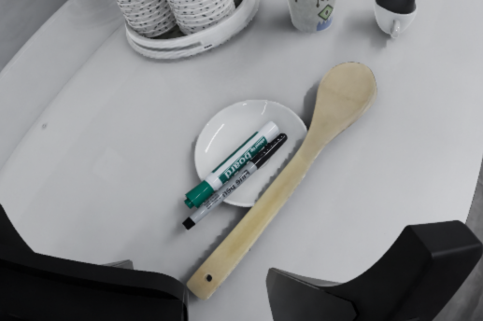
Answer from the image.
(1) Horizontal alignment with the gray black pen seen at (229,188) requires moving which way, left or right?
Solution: Going by the photo, right.
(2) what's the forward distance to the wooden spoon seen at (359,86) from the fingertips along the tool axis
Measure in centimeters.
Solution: 18.3 centimeters.
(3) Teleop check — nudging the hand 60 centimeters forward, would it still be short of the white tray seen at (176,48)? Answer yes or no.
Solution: No
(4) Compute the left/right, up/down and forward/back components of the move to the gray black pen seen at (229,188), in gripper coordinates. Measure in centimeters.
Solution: In the tool frame, the offset from the fingertips to the gray black pen seen at (229,188) is 2.1 centimeters right, 2.7 centimeters down and 12.5 centimeters forward.
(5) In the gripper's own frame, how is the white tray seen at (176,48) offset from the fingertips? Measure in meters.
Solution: Shift 0.047 meters left, 0.079 meters up and 0.308 meters forward.
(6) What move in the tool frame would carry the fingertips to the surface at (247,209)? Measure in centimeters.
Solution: The fingertips will meet the surface at (247,209) after a gripper-frame move of 4.0 centimeters right, 5.6 centimeters down and 12.9 centimeters forward.
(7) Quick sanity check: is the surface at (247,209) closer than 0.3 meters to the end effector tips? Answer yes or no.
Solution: Yes
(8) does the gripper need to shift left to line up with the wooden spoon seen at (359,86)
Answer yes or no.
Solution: No
